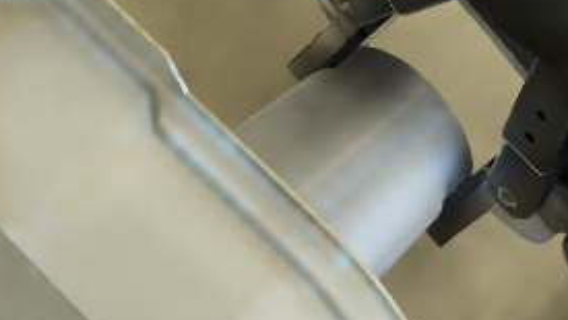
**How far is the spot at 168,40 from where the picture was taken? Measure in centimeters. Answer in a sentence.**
In camera coordinates, the spot at 168,40 has a depth of 76.9 centimetres.

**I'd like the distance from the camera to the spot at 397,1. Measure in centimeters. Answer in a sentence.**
The range from the camera to the spot at 397,1 is 67.1 centimetres.

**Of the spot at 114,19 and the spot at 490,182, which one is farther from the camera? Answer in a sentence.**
Seen from the camera, of the spot at 490,182 and the spot at 114,19 the further one is the spot at 490,182.

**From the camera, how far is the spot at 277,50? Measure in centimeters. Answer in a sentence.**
The range from the camera to the spot at 277,50 is 77.0 centimetres.

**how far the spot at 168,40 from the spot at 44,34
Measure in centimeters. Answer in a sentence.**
The actual distance between the spot at 168,40 and the spot at 44,34 is close to 20.7 centimetres.

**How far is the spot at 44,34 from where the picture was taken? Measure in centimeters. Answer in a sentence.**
The spot at 44,34 lies at roughly 56.3 centimetres from the camera.

